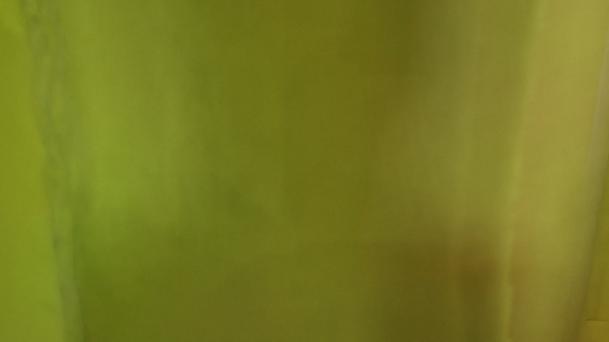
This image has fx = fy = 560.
**Question:** Distance, the spot at pixel column 221, row 27 to the spot at pixel column 444, row 95, in cm? Tell me briefly.
**Answer:** Looks like 3.8 cm.

**Question:** How far back from the lens is the spot at pixel column 31, row 310, in cm? Tell me briefly.
**Answer:** 8.9 cm from the camera.

**Question:** Range to the spot at pixel column 538, row 264, in cm? Tell me briefly.
**Answer:** 10.0 cm, roughly.

**Question:** From where this photo was taken, how far away is the spot at pixel column 405, row 184, in cm? Answer in a sentence.
**Answer:** It's roughly 9.6 cm from the lens.

**Question:** Taking 19 cm as the threshold, is the spot at pixel column 299, row 322 beyond it from the camera?
**Answer:** no

